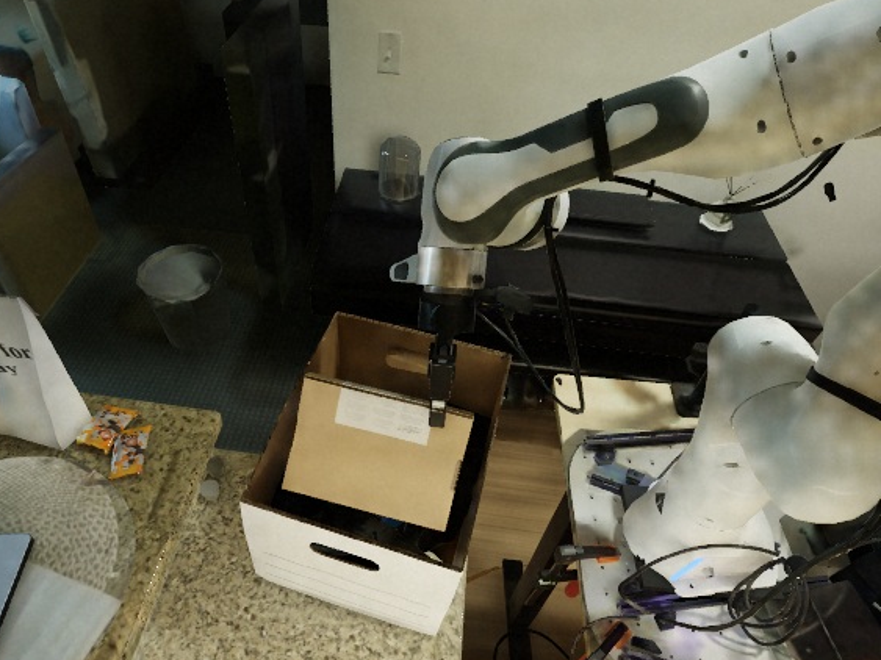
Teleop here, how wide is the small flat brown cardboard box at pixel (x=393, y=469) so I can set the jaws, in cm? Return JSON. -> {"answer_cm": 22.8}
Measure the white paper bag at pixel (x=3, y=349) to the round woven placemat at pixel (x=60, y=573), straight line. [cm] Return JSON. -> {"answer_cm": 34.0}
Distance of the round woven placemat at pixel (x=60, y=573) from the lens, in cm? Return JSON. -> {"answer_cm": 83.1}
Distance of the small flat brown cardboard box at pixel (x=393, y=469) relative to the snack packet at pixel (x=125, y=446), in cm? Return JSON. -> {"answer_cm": 49.1}
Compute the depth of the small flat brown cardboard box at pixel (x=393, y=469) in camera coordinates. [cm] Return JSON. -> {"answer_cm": 76.4}
